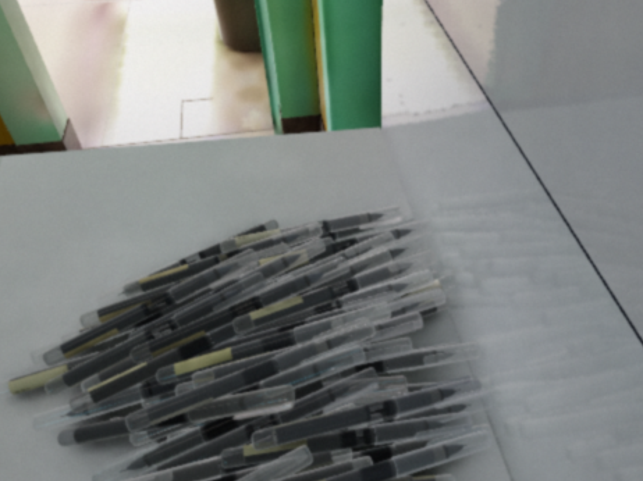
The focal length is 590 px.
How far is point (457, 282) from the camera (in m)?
0.40
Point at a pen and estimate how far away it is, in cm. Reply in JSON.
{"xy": [191, 331], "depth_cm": 35.6}
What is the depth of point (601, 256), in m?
0.21
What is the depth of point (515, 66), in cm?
25.8
